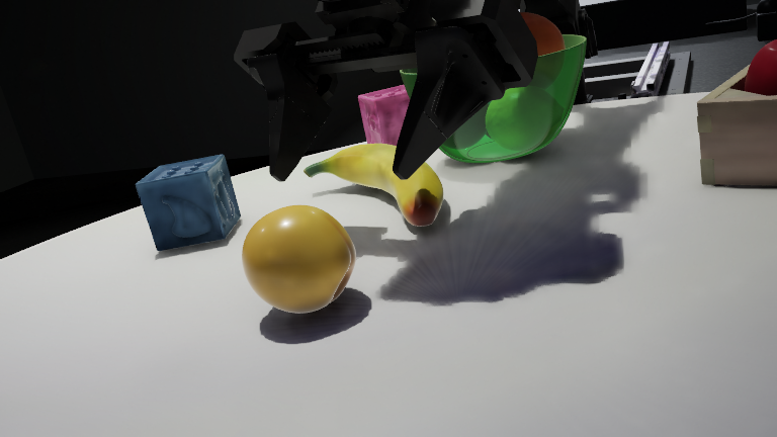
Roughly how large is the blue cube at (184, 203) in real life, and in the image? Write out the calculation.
Physical span ≈ 7.5 cm
Edges: (144, 215), (234, 190)
Span in the image = √((234 - 144)² + (215 - 190)²) = 93 px
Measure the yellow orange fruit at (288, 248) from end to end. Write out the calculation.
Physical span ≈ 5.7 cm
Edges: (259, 219), (336, 297)
Span in the image = √((336 - 259)² + (297 - 219)²) = 110 px
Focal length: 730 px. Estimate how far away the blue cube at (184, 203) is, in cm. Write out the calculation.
Depth = focal length × physical span / span in the image = 730 × 7.5 / 93 = 58.9 cm
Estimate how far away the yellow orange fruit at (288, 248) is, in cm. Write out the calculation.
Depth = focal length × physical span / span in the image = 730 × 5.7 / 110 = 37.8 cm
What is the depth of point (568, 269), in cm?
37.7
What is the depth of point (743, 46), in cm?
126.9
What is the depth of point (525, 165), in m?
0.576
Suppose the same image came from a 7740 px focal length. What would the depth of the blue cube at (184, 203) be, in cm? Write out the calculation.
Depth = focal length × physical span / span in the image = 7740 × 7.5 / 93 = 624.2 cm
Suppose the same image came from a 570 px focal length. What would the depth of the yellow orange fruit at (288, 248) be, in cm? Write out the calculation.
Depth = focal length × physical span / span in the image = 570 × 5.7 / 110 = 29.5 cm
